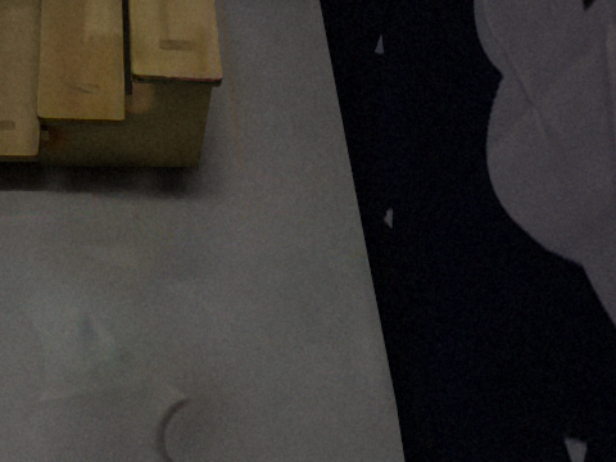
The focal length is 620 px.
Is the point at (325,69) at a shallower depth than the point at (249,279)? (yes/no)
=> no
Which one is more in the foreground, the point at (218,164) or the point at (347,448)?
=> the point at (347,448)
For this image, is the point at (392,456) less than 100 cm away from the camera? (yes/no)
=> yes
Give me the range from the camera to the point at (21,302). Answer in cm.
=> 52.5 cm
